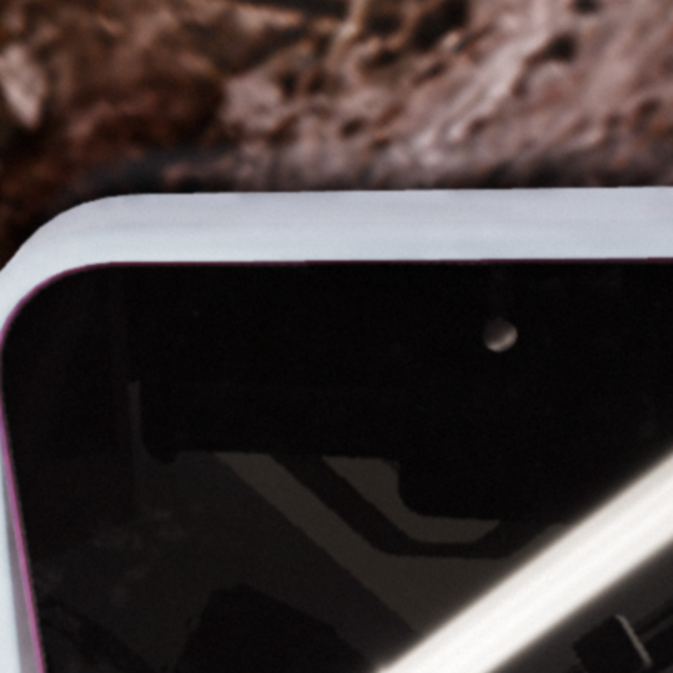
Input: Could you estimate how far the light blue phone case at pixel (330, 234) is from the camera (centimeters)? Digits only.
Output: 10.5
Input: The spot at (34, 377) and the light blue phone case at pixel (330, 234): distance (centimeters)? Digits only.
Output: 2.9
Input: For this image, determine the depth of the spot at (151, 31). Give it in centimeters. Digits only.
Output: 11.2
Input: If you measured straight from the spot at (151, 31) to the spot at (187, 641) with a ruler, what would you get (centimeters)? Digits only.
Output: 5.6
